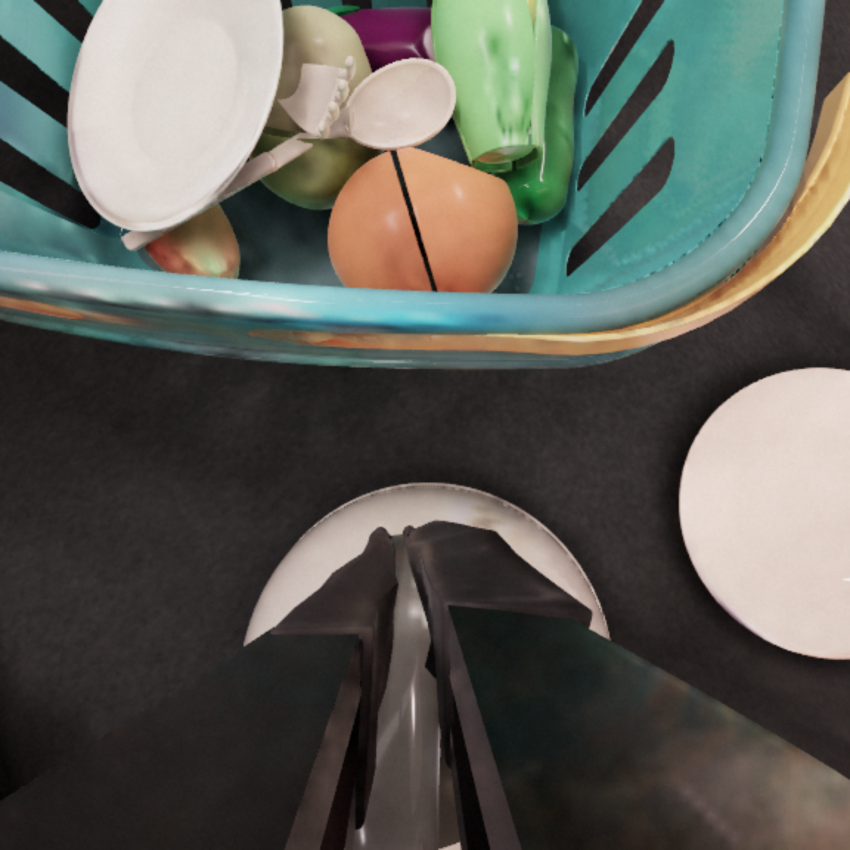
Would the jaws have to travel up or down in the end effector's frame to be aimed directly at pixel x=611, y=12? In the gripper's own frame, pointing straight at pixel x=611, y=12 requires the gripper to move up.
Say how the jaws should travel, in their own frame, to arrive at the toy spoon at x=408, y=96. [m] It's 0.002 meters left, 0.068 meters up and 0.160 meters forward in the gripper's frame.
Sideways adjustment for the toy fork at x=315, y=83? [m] Should be 0.030 meters left.
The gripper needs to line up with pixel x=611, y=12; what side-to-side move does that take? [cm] Something like 6.7 centimeters right.
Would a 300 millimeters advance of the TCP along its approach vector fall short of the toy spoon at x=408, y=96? No.
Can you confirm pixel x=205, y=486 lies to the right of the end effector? No.
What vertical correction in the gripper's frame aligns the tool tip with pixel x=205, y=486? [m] For the arm to point straight at pixel x=205, y=486, its up/down shift in the gripper frame is 0.067 meters down.
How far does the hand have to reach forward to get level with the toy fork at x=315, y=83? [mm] 150 millimeters from the fingertips.
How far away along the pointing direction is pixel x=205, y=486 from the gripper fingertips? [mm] Pixel x=205, y=486: 139 millimeters.
